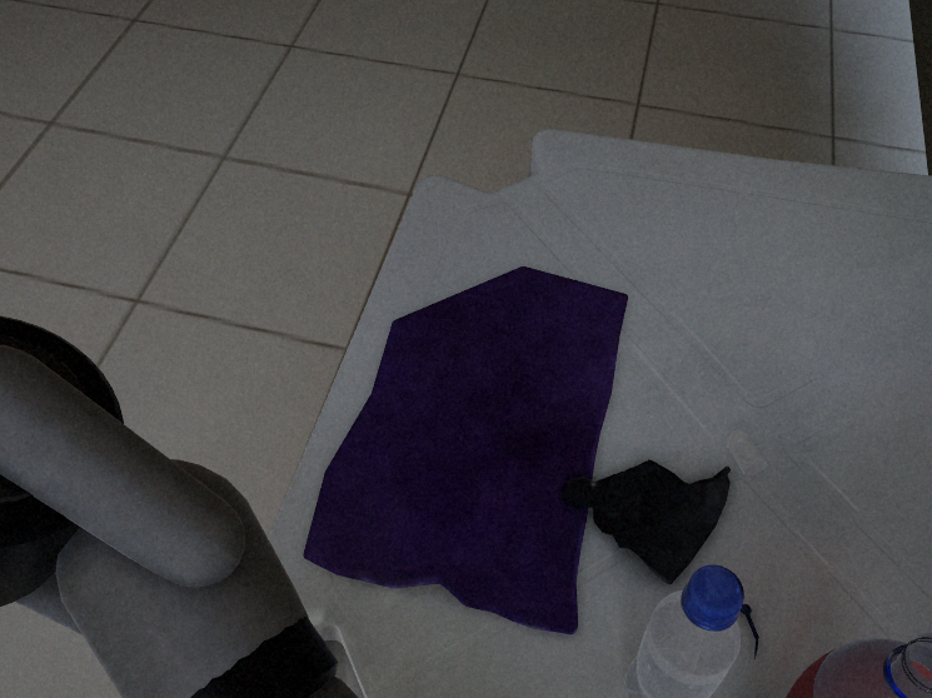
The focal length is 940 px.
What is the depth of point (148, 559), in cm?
30.0
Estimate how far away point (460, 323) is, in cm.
92.3
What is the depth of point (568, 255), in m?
0.98
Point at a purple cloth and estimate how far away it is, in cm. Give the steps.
Location: (410, 469)
Endpoints: (365, 403), (593, 464)
Apparent size = sqrt((593 - 365)**2 + (464 - 403)**2) = 236 px
True size ~ 21.4 cm
Depth = focal length * true size / apparent size = 940 * 21.4 / 236 = 85.2 cm
